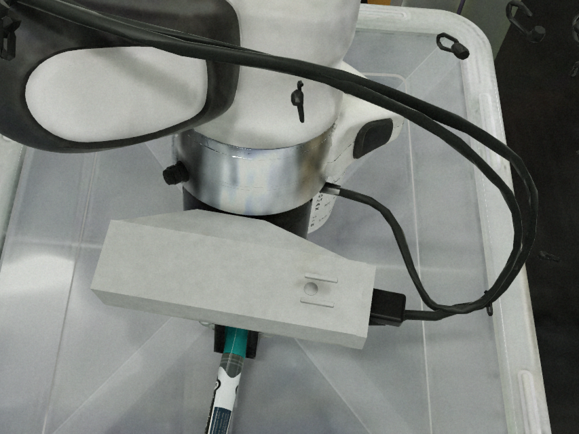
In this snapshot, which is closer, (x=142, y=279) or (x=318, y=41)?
(x=318, y=41)

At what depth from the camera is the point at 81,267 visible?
596 mm

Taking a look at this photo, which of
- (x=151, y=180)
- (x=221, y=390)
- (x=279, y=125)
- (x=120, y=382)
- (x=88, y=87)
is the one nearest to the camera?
(x=88, y=87)

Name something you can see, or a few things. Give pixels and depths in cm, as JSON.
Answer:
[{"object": "marker pen", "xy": [227, 371], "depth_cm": 52.5}]

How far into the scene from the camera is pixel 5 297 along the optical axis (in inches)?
22.63

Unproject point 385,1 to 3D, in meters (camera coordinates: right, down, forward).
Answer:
(0.182, -0.408, 1.426)

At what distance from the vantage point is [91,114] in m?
0.29

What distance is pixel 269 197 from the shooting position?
379 millimetres

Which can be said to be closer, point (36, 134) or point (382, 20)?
point (36, 134)

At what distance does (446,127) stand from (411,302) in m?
0.18

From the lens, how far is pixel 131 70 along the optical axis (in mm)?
285

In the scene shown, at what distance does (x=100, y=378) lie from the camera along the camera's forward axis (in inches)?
21.73

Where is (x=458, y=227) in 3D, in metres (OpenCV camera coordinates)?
(0.143, 0.009, 0.639)

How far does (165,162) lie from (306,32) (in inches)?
14.30

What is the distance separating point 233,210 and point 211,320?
5.7 centimetres

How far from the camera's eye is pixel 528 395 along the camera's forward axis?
1.832 ft

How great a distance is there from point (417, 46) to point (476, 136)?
1.564 feet

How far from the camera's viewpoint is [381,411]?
0.56 m
